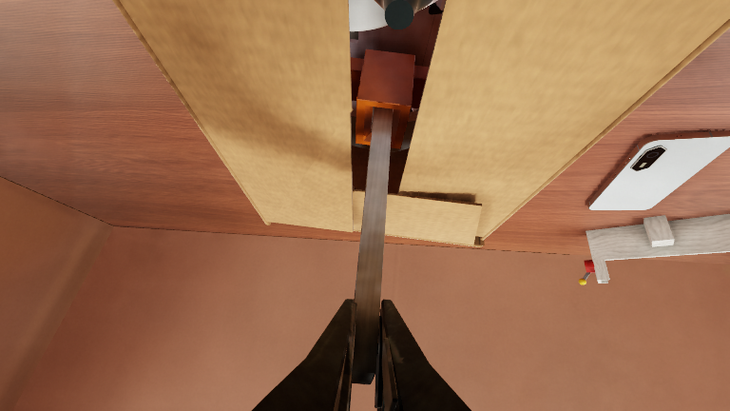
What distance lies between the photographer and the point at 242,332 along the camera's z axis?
60.1 centimetres

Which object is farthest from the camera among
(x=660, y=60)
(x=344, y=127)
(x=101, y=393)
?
(x=101, y=393)

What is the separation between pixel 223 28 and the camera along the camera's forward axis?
77mm

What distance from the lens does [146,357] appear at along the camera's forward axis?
608 mm

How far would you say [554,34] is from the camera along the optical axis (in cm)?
6.7

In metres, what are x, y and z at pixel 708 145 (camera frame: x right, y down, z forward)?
(0.321, -0.056, 0.273)

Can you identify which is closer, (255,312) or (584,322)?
(584,322)

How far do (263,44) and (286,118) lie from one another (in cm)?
2.8

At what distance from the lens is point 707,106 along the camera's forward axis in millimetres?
247

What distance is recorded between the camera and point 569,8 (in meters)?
0.06

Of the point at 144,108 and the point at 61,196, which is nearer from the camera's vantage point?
the point at 144,108

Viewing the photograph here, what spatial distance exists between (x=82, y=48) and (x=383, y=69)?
326mm

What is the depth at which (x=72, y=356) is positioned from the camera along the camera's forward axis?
0.63m

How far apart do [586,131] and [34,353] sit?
1014 millimetres

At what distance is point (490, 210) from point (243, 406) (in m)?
0.61

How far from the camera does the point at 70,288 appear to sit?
0.69 metres

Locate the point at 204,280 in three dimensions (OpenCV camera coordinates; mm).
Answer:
(-367, 171, 669)
